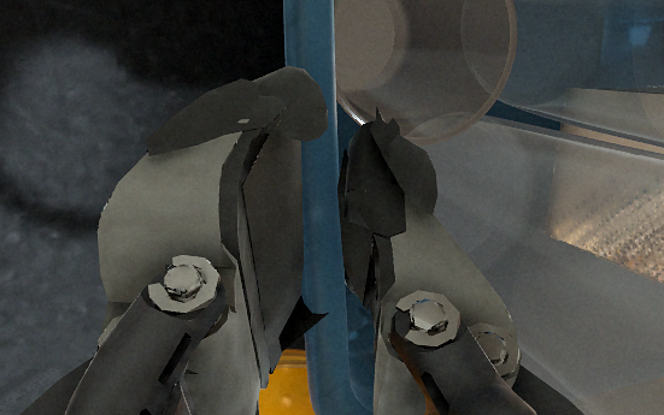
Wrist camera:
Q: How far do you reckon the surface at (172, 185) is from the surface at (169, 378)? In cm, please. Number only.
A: 2.6
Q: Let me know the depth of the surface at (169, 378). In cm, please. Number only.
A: 7.4
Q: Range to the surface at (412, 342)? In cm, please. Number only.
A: 8.2
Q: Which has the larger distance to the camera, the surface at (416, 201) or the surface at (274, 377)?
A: surface at (274, 377)
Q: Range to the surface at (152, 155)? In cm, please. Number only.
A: 8.8
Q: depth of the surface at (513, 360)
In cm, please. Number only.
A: 8.9
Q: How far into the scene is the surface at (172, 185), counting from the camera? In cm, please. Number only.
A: 8.5
